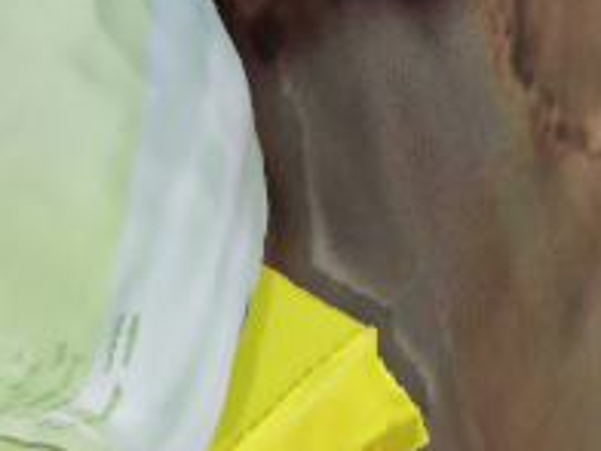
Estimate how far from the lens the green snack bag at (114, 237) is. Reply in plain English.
Around 19.6cm.

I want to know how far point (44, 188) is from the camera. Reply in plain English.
Around 18.5cm.

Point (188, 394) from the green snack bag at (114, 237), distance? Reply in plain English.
3.6cm or so.

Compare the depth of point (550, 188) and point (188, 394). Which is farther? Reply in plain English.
That would be point (550, 188).

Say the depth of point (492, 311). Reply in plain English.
About 35.3cm.

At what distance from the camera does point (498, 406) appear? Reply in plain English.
Estimated at 33.6cm.

